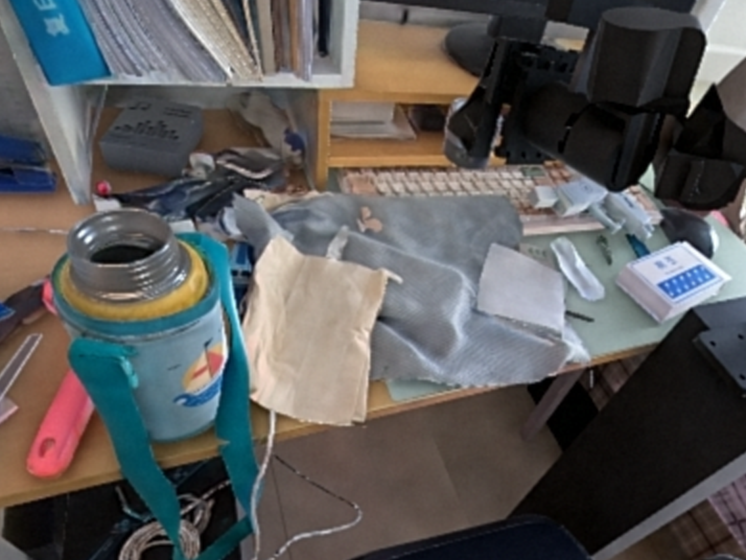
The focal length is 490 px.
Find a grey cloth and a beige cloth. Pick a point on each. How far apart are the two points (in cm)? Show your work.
Grey cloth: at (447, 238), depth ≈ 57.2 cm
Beige cloth: at (296, 298), depth ≈ 45.1 cm
Gap across the image ≈ 16.2 cm
Depth gap = 57.2 − 45.1 = 12.1 cm
Total distance = √(gap across the image² + depth gap²) = √(16.2² + 12.1²) = 20.2 cm
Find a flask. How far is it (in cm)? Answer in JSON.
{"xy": [162, 376], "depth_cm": 30.7}
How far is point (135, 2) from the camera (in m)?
0.37
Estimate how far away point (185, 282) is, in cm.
29.0
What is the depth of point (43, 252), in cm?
45.5
